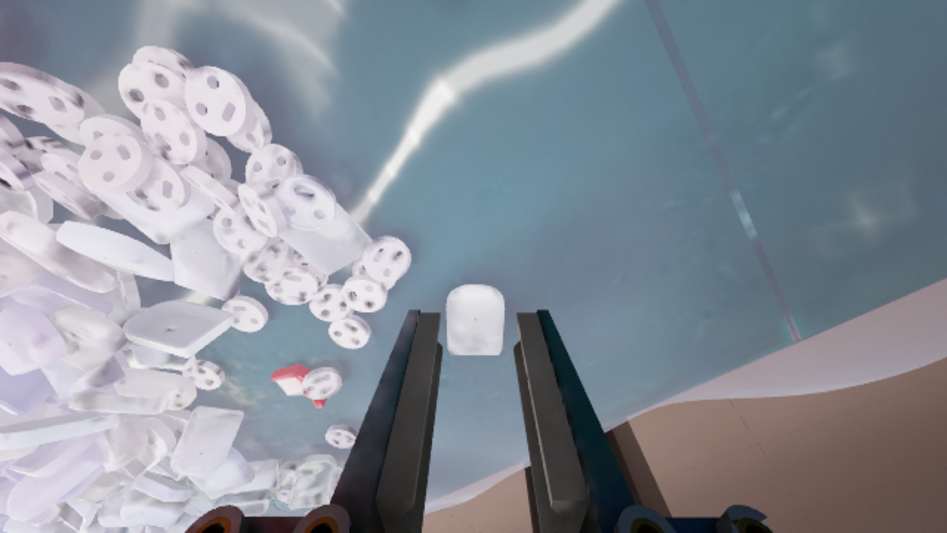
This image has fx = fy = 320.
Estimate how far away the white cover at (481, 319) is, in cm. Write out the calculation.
True span ≈ 2.2 cm
Edges: (446, 319), (504, 319)
Span in the image = 504 − 446 = 58 px
Distance = focal length × true span ÷ span in the image = 320 × 2.2 ÷ 58 = 12.1 cm
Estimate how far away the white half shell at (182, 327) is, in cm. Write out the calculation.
True span ≈ 3.3 cm
Edges: (134, 315), (217, 337)
Span in the image = √((217 − 134)² + (337 − 315)²) = 86 px
Distance = focal length × true span ÷ span in the image = 320 × 3.3 ÷ 86 = 12.3 cm
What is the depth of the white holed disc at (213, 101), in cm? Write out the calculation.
True span ≈ 1.9 cm
Edges: (185, 101), (253, 101)
Span in the image = 253 − 185 = 68 px
Distance = focal length × true span ÷ span in the image = 320 × 1.9 ÷ 68 = 8.9 cm
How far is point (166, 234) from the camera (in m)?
0.11
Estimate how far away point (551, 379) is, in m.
0.09
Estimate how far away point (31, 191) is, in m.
0.11
